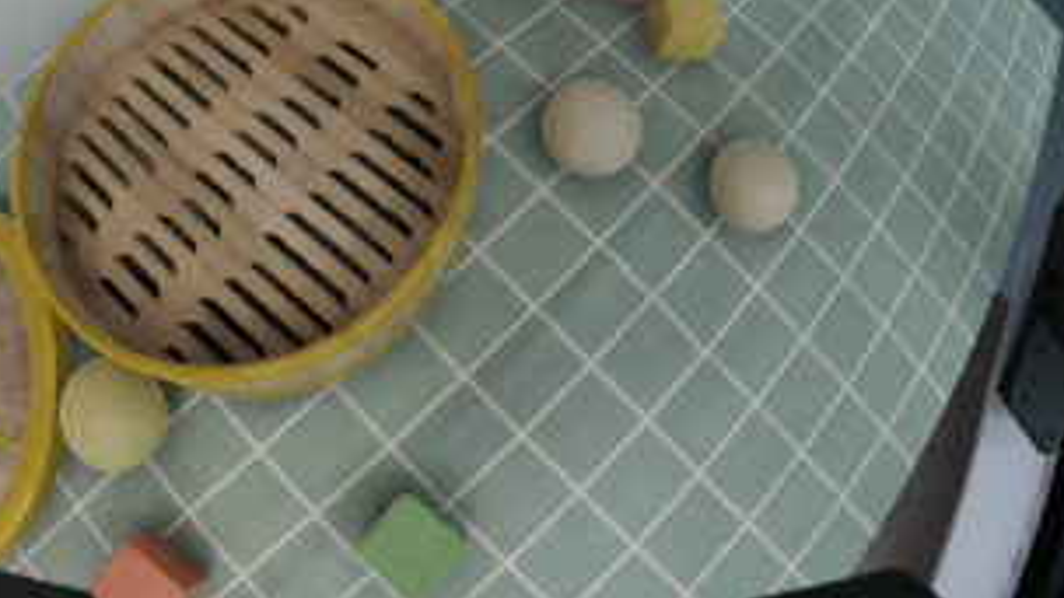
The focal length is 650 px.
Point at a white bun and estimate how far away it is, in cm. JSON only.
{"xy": [582, 145], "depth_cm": 30.5}
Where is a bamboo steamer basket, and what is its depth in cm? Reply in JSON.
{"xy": [61, 138], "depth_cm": 29.4}
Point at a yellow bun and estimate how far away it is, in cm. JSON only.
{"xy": [124, 435], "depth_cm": 24.8}
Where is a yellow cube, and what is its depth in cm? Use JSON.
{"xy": [673, 22], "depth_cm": 32.4}
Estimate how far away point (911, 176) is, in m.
0.345
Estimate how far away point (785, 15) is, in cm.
37.6
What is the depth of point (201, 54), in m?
0.314
